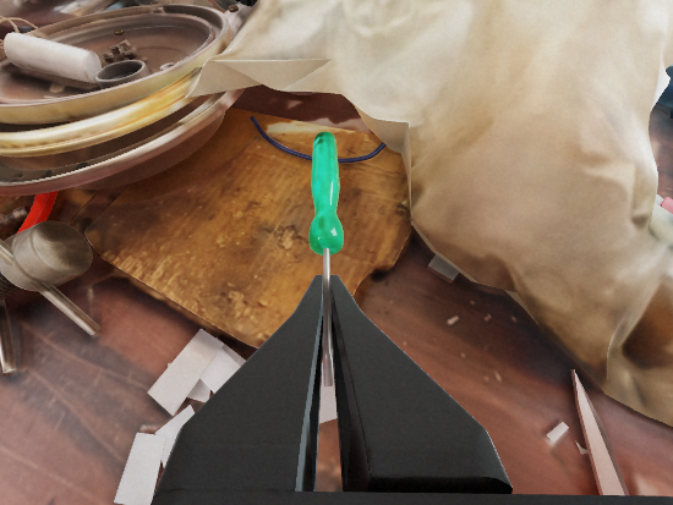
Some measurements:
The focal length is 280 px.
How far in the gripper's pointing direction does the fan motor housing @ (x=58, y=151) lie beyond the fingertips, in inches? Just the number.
2.2
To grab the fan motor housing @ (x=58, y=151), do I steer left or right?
left
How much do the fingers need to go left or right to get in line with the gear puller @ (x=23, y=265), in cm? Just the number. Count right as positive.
-15.5
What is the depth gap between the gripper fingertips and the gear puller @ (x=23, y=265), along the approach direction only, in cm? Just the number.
2.2
